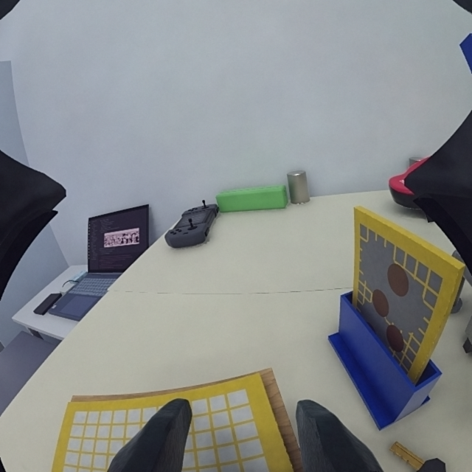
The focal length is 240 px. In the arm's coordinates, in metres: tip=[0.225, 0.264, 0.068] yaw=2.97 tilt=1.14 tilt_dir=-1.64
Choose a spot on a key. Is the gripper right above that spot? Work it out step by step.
Key: at (398, 447)
Spot straight below the gripper: (249, 421)
Offset right in the picture ≈ 0.094 m
Offset up in the picture ≈ -0.020 m
Picture right, in the arm's axes = (cos(yaw), sin(yaw)) = (cos(2.97), sin(2.97)) = (-0.985, 0.171)
Picture up, in the arm's axes = (-sin(yaw), cos(yaw)) = (-0.171, -0.985)
Move = offset right × picture right + offset up × picture up = 0.094 × (-0.985, 0.171) + (-0.020) × (-0.171, -0.985) = (-0.089, 0.036) m
Target = tip + move = (0.225, 0.264) + (-0.089, 0.036) = (0.136, 0.300) m
Length of the move = √((-0.089)² + 0.036²) = 0.096 m
Lined up (within 0.02 m)? 0.096 ≥ 0.02, so no
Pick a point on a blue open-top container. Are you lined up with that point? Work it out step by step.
Blue open-top container: at (384, 390)
Spot straight below the gripper: (249, 421)
Offset right in the picture ≈ 0.094 m
Offset up in the picture ≈ 0.026 m
Picture right, in the arm's axes = (cos(yaw), sin(yaw)) = (cos(2.97), sin(2.97)) = (-0.985, 0.171)
Picture up, in the arm's axes = (-sin(yaw), cos(yaw)) = (-0.171, -0.985)
Move = offset right × picture right + offset up × picture up = 0.094 × (-0.985, 0.171) + 0.026 × (-0.171, -0.985) = (-0.097, -0.010) m
Target = tip + move = (0.225, 0.264) + (-0.097, -0.010) = (0.128, 0.254) m
Length of the move = √((-0.097)² + (-0.010)²) = 0.098 m
Lined up (within 0.02 m)? 0.098 ≥ 0.02, so no
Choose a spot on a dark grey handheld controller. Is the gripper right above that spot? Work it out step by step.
Dark grey handheld controller: at (188, 233)
Spot straight below the gripper: (249, 421)
Offset right in the picture ≈ -0.123 m
Offset up in the picture ≈ 0.414 m
Picture right, in the arm's axes = (cos(yaw), sin(yaw)) = (cos(2.97), sin(2.97)) = (-0.985, 0.171)
Picture up, in the arm's axes = (-sin(yaw), cos(yaw)) = (-0.171, -0.985)
Move = offset right × picture right + offset up × picture up = -0.123 × (-0.985, 0.171) + 0.414 × (-0.171, -0.985) = (0.050, -0.429) m
Target = tip + move = (0.225, 0.264) + (0.050, -0.429) = (0.275, -0.165) m
Length of the move = √(0.050² + (-0.429)²) = 0.432 m
Lined up (within 0.02 m)? 0.432 ≥ 0.02, so no
